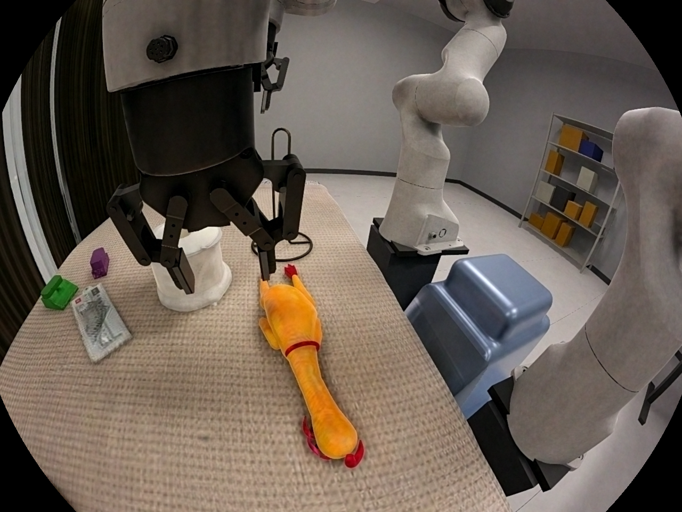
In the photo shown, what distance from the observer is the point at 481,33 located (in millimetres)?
332

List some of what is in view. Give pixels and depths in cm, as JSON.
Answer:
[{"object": "green toy block", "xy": [59, 287], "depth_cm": 26.1}, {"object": "purple toy block", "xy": [97, 264], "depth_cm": 32.7}, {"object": "orange rubber chicken", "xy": [284, 314], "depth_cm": 28.8}]

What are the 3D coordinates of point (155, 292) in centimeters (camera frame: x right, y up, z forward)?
(-31.2, -6.1, 34.4)

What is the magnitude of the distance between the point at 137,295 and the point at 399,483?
0.46m

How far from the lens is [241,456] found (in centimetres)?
17.9

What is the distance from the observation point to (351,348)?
0.32 meters

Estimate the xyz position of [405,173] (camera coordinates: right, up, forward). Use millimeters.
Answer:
(135, 174, 503)

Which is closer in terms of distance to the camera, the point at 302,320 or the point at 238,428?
the point at 238,428

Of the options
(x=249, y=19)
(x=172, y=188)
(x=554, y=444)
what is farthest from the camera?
(x=554, y=444)

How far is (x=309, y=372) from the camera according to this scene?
0.818 feet

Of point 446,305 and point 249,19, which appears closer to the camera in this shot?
point 249,19

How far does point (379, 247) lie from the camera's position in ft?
2.00

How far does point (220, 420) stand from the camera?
207mm

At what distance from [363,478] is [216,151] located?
0.28 metres

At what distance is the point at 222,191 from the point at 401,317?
1.054 ft

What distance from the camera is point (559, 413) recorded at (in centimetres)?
15.5

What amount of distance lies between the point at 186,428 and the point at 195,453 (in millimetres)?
31

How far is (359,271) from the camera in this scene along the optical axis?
18.52 inches
